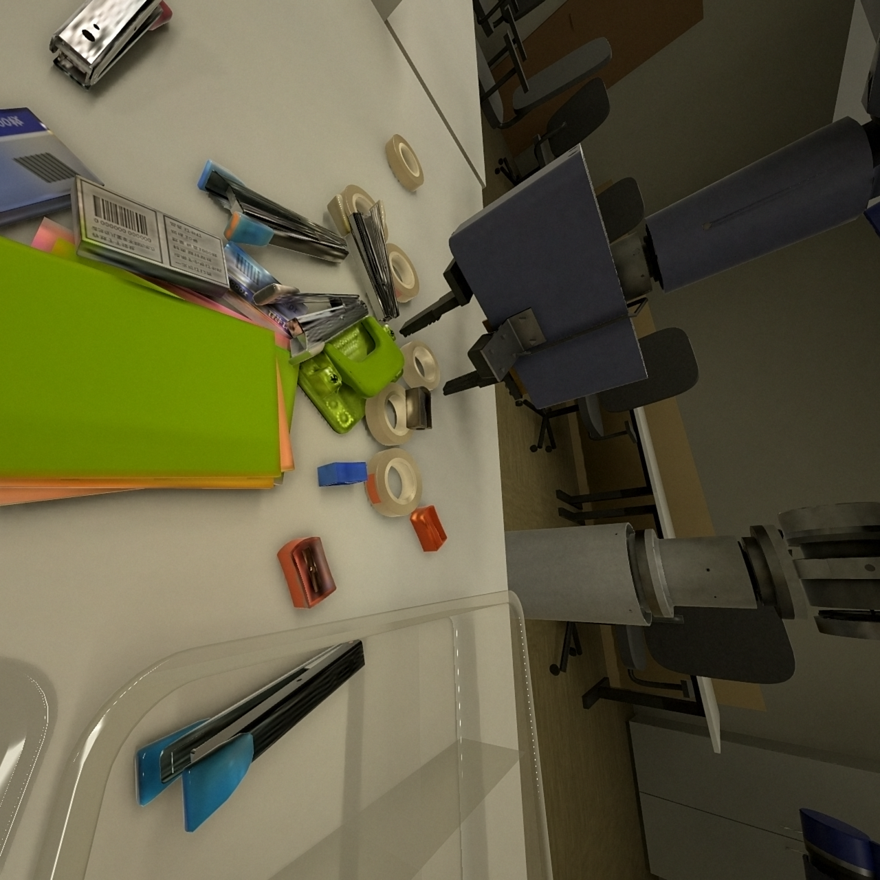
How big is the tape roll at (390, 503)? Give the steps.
True size ≈ 4.8 cm
Edges: (388, 449), (398, 516)
Apparent size = √((398 − 388)² + (516 − 449)²) = 68 px
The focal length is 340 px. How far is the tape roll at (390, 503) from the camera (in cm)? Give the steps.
Depth = focal length × true size ÷ apparent size = 340 × 4.8 ÷ 68 = 24.0 cm
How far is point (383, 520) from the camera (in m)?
0.247
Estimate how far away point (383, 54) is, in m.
0.421
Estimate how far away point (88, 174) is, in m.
0.143
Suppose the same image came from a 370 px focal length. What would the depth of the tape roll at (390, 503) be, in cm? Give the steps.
Depth = focal length × true size ÷ apparent size = 370 × 4.8 ÷ 68 = 26.1 cm
